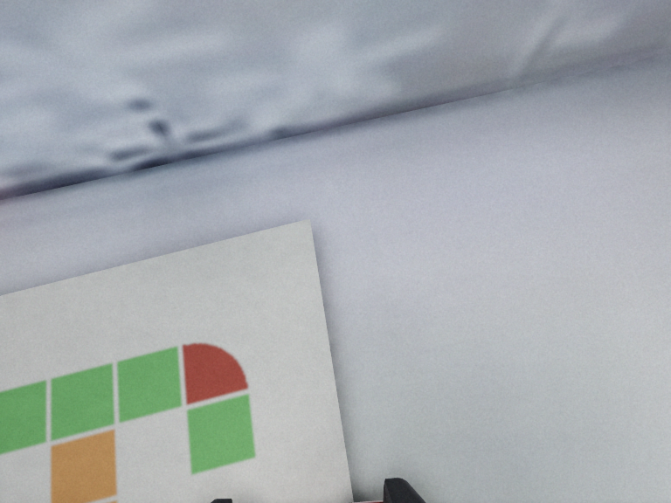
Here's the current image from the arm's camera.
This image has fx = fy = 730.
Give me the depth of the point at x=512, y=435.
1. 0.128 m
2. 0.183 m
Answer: 1.
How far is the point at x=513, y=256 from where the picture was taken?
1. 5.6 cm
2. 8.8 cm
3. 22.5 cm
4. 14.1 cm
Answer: 4.
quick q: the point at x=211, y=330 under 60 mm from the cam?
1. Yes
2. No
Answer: 2.
